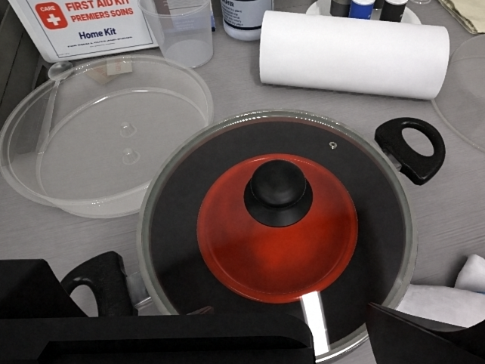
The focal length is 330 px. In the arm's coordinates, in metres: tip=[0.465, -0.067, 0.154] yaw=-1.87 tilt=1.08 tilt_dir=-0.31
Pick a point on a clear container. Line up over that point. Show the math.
Clear container: pixel (116, 135)
Going straight down, the gripper lands at: (286, 347)
Offset right in the picture ≈ -0.240 m
Offset up in the picture ≈ 0.284 m
Picture right, in the arm's axes = (cos(yaw), sin(yaw)) = (cos(-1.87), sin(-1.87)) = (-0.295, -0.956)
Picture up, in the arm's axes = (-sin(yaw), cos(yaw)) = (0.956, -0.295)
Move = offset right · picture right + offset up · picture up = -0.240 · (-0.295, -0.956) + 0.284 · (0.956, -0.295) = (0.342, 0.146) m
New position = tip + move = (0.465, -0.067) + (0.342, 0.146) = (0.807, 0.079) m
Length of the move = √(0.342² + 0.146²) = 0.372 m
Already lined up (within 0.02 m)? 0.372 ≥ 0.02, so no
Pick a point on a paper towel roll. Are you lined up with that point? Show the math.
Paper towel roll: pixel (295, 50)
Going straight down, the gripper lands at: (286, 347)
Offset right in the picture ≈ 0.021 m
Offset up in the picture ≈ 0.387 m
Picture right, in the arm's axes = (cos(yaw), sin(yaw)) = (cos(-1.87), sin(-1.87)) = (-0.295, -0.956)
Picture up, in the arm's axes = (-sin(yaw), cos(yaw)) = (0.956, -0.295)
Move = offset right · picture right + offset up · picture up = 0.021 · (-0.295, -0.956) + 0.387 · (0.956, -0.295) = (0.364, -0.134) m
New position = tip + move = (0.465, -0.067) + (0.364, -0.134) = (0.829, -0.201) m
Length of the move = √(0.364² + (-0.134)²) = 0.388 m
Lined up (within 0.02 m)? 0.388 ≥ 0.02, so no
